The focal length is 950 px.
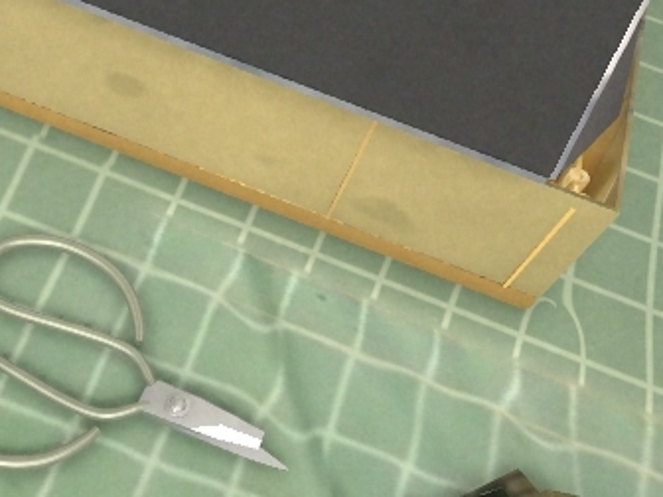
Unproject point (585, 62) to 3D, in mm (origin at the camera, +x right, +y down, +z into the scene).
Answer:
(114, -85, 465)

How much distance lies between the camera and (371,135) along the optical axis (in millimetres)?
505

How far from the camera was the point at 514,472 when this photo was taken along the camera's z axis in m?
0.514

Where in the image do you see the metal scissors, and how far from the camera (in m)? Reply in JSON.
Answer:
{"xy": [154, 405], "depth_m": 0.477}

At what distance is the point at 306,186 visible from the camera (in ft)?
1.808

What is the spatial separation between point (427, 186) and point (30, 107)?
0.238 metres

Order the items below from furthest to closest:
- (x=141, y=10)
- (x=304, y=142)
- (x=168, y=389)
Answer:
(x=304, y=142) → (x=168, y=389) → (x=141, y=10)

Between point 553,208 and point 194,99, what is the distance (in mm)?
197

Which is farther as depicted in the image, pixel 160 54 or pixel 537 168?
pixel 160 54

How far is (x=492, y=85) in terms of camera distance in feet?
1.512

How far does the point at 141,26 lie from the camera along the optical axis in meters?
0.449

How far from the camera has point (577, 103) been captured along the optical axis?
0.464 m

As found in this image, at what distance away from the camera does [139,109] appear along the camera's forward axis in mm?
533

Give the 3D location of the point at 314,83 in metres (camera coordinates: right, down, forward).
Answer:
(-0.009, -0.077, 0.452)

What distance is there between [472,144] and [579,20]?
0.247ft

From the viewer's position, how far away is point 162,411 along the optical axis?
18.76 inches

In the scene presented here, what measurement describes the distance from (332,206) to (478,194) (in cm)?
8.4

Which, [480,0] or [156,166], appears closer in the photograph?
[480,0]
